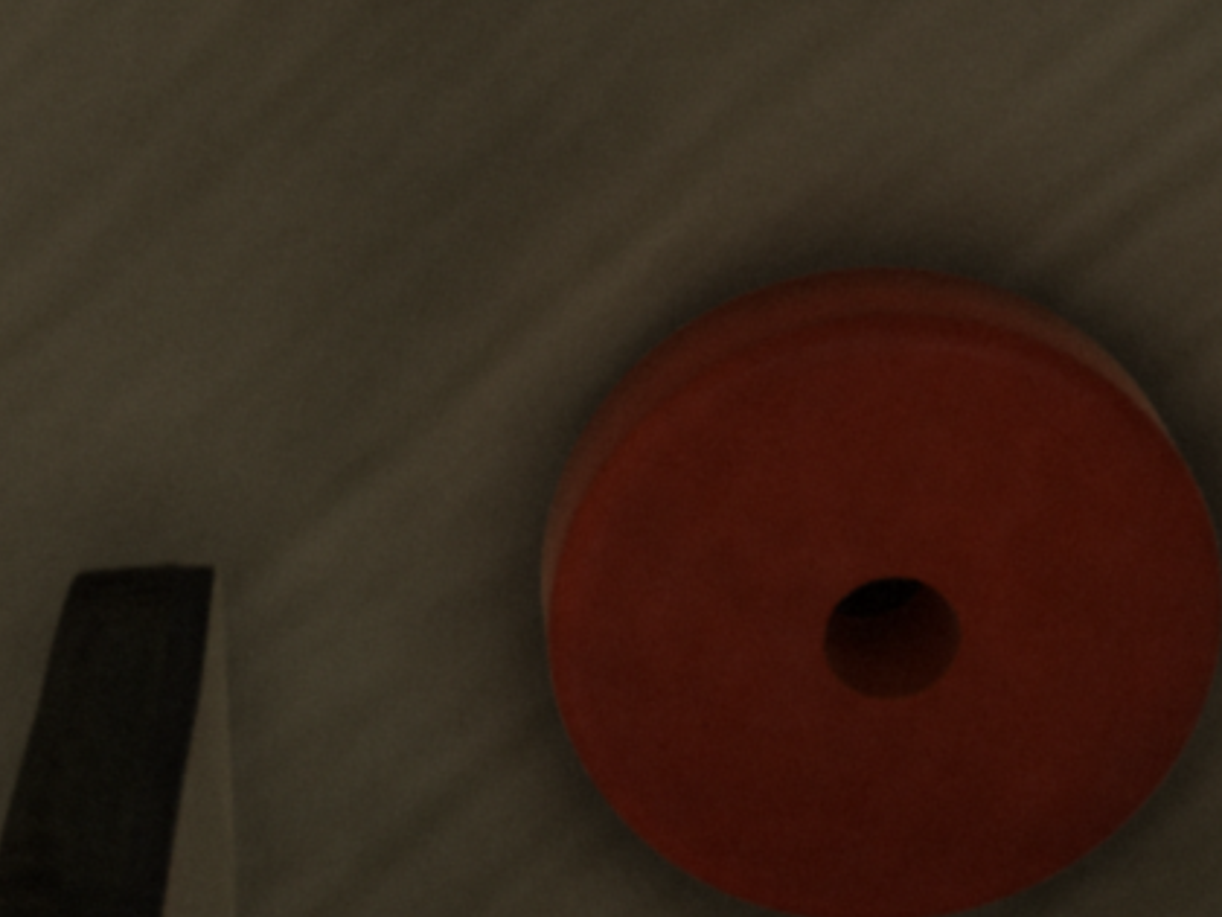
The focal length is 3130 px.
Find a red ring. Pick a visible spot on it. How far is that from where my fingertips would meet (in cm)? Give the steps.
Where the fingertips would meet: at (1015, 615), depth ≈ 17.0 cm
Red ring: at (1022, 650), depth ≈ 17.0 cm
Ahead = object depth - fingertip depth = 17.0 - 17.0 = 0.0 cm
Right of the fingertips ≈ 0.0 cm
Down from the fingertips ≈ 0.2 cm
Total distance = √(ahead² + right² + down²) = √(0.0² + 0.0² + 0.2²) = 0.2 cm
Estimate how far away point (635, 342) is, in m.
0.174
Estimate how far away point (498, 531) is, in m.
0.178
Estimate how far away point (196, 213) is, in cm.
17.1
